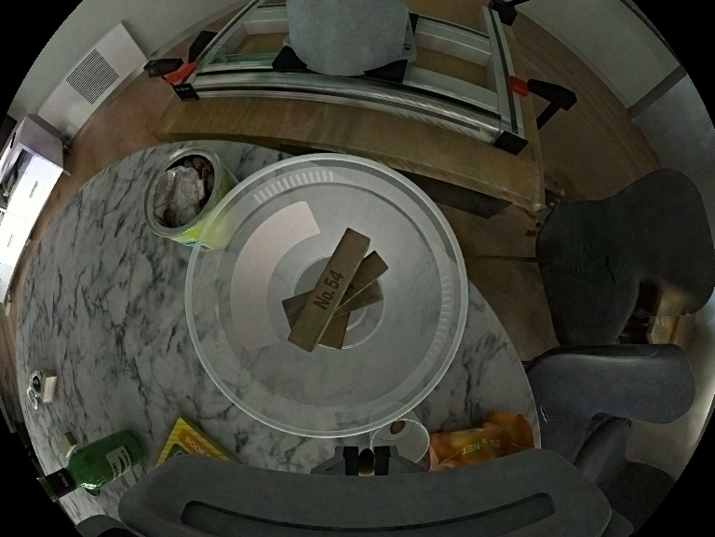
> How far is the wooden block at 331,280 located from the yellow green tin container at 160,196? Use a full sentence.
The direct distance between the wooden block at 331,280 and the yellow green tin container at 160,196 works out to 18.8 cm.
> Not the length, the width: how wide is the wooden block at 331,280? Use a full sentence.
The wooden block at 331,280 is roughly 1.7 cm across.
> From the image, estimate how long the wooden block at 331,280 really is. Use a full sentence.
The estimated length of the wooden block at 331,280 is 7.3 cm.
